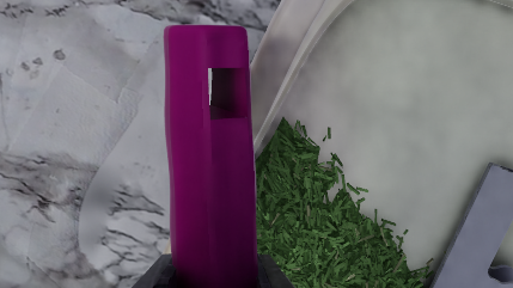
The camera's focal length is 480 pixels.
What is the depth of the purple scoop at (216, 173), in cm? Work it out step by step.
Physical size ~ 2.1 cm
Edges: (170, 176), (255, 172)
Size in pixels = sqrt((255 - 170)**2 + (176 - 172)**2) = 85 px
Distance = focal length * physical size / size in pixels = 480 * 2.1 / 85 = 11.9 cm
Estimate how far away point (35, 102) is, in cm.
25.2
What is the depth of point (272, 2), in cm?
23.4
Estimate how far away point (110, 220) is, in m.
0.27
